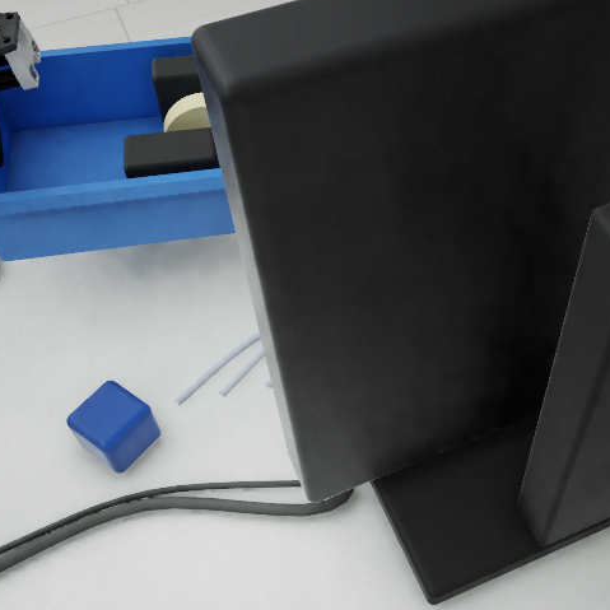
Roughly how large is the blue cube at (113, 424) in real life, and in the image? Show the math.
Actual size ≈ 5.6 cm
Opposite edges: (87, 398), (142, 453)
Apparent size = √((142 - 87)² + (453 - 398)²) = 78 px
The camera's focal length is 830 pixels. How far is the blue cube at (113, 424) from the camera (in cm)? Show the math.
Distance from the camera = focal length · actual size / apparent size = 830 · 5.6 / 78 = 59.6 cm
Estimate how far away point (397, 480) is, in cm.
57.2
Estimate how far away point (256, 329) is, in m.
0.681
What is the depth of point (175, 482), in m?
0.601
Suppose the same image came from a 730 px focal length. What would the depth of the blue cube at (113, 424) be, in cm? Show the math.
Distance from the camera = focal length · actual size / apparent size = 730 · 5.6 / 78 = 52.4 cm
